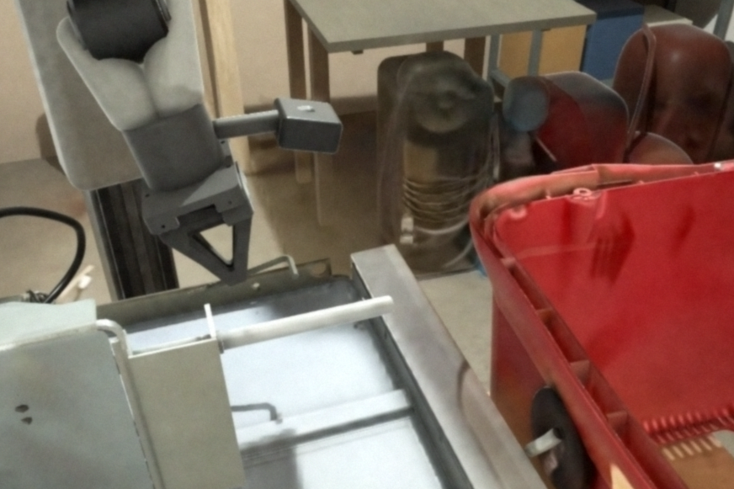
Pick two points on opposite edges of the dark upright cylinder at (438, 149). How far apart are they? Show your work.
Physical span ≈ 67.2 cm
Endpoints: (438, 50), (438, 273)
Apparent span = 273 - 50 = 223 px
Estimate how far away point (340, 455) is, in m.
0.528
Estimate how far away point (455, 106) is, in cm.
198.4
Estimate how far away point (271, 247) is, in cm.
248.7
